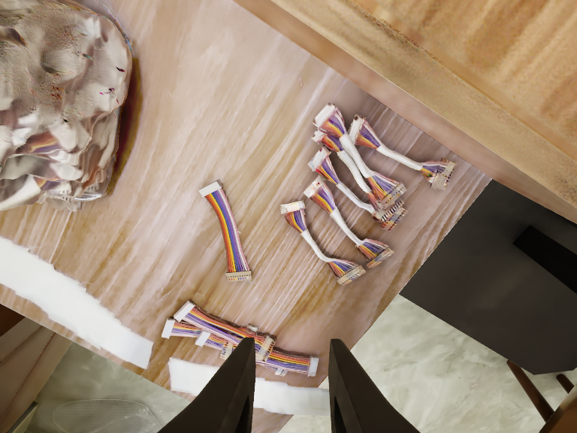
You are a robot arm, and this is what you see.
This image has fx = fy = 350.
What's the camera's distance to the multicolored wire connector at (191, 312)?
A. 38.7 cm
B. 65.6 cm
A

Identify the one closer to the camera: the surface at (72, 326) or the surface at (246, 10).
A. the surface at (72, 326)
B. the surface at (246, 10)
B

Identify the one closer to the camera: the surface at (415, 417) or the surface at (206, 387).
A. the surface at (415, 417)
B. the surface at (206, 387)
B

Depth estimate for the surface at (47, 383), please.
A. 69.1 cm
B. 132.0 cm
B

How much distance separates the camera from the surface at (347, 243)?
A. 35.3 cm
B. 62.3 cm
A

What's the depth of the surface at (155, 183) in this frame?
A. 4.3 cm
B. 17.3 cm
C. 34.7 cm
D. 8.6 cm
C

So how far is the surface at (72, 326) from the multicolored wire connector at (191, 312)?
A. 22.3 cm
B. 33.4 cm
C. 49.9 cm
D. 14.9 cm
D

